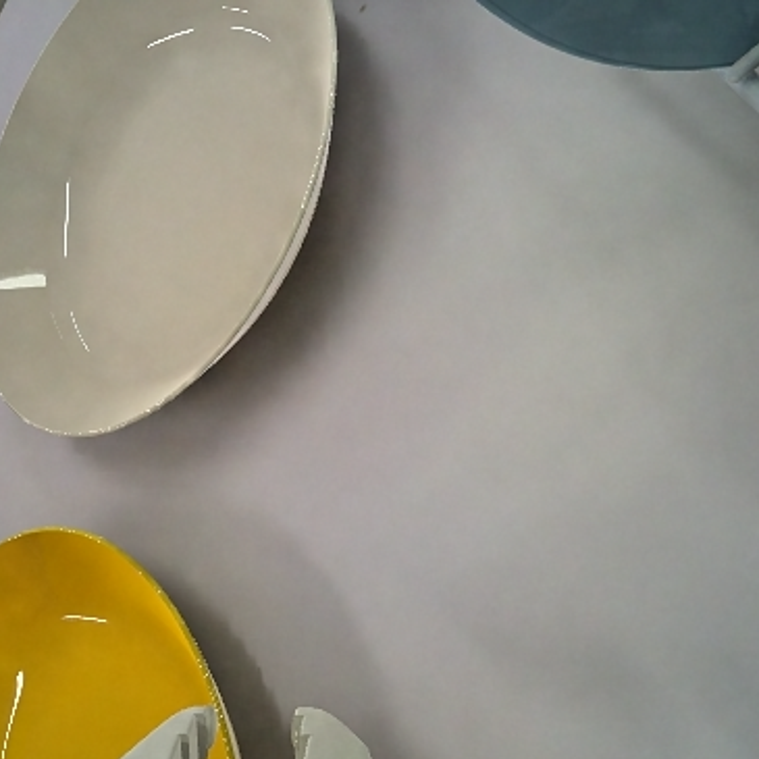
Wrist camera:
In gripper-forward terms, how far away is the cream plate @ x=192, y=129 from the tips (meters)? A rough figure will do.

Roughly 0.16 m.

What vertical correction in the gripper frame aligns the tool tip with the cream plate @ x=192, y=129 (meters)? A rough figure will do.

It's 0.16 m up in the gripper's frame.

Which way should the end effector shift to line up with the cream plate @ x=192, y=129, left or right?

Should be left.

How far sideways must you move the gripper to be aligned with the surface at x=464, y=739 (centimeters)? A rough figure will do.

Probably 5 cm to the right.

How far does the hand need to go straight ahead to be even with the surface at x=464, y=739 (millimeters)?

Around 13 mm forward.

